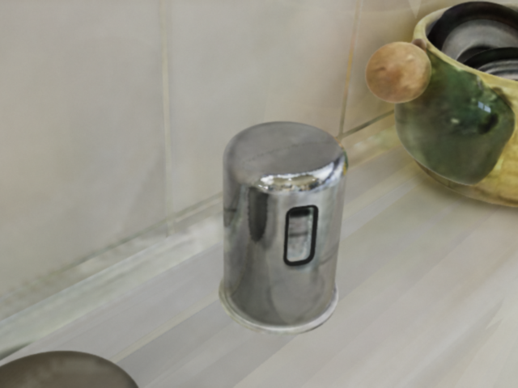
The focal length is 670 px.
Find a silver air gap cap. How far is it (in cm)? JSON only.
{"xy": [273, 292], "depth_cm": 23.2}
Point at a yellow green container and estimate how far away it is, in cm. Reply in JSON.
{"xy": [482, 113], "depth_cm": 28.3}
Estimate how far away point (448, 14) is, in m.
0.346
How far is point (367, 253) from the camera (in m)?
0.283
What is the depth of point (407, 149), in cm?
32.5
